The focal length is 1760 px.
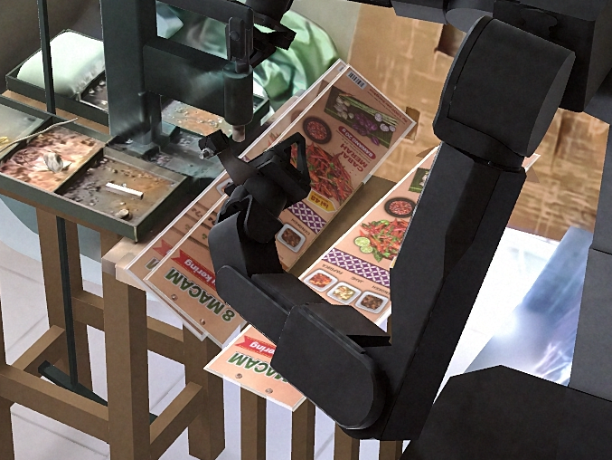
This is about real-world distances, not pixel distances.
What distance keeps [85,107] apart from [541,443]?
0.840 m

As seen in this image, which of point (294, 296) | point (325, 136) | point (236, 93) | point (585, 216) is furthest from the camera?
point (585, 216)

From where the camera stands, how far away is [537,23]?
186.5cm

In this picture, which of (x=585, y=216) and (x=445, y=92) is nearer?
(x=445, y=92)

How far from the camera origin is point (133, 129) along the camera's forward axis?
96.55 inches

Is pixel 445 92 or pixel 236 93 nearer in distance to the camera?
pixel 445 92

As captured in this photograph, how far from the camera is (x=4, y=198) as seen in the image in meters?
3.246

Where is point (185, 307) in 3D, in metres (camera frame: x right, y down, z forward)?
(-0.150, 0.096, 2.197)

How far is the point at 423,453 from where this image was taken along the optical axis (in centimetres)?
261.7

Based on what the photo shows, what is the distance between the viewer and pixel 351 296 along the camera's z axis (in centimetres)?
225.9

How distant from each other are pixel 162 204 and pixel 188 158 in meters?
0.104

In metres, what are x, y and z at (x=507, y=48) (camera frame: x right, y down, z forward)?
(0.206, -0.185, 1.796)

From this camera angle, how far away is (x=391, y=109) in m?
2.580

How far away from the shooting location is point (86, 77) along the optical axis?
8.474 ft

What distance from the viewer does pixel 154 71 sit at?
2.372 meters

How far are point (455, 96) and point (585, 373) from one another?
54.0 centimetres

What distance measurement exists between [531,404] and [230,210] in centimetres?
76.6
